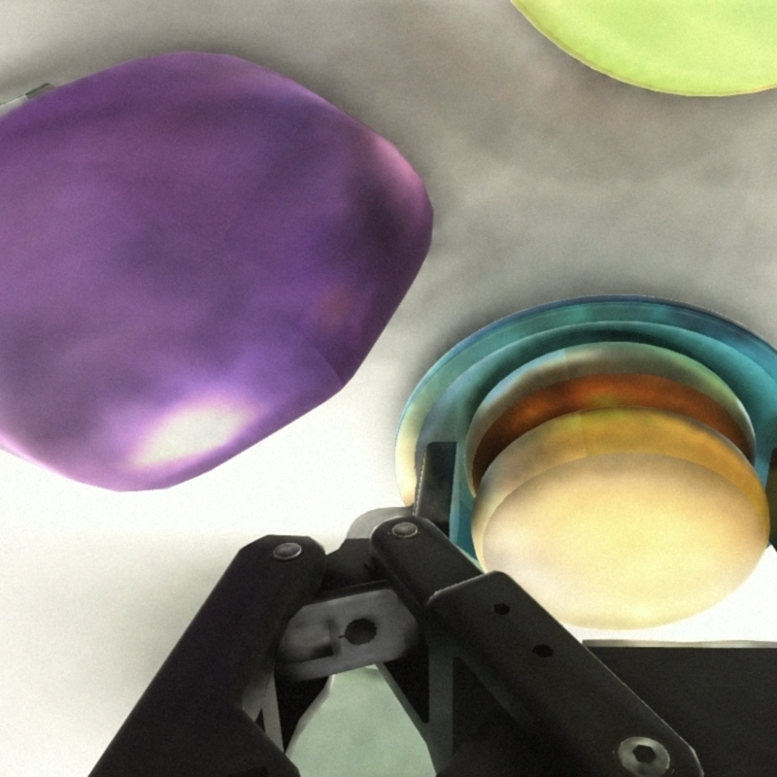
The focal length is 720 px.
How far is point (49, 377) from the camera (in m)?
0.09
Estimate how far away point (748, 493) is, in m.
0.14
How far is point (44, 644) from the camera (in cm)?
24.4
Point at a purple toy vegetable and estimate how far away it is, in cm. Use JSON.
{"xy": [213, 250], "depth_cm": 9.2}
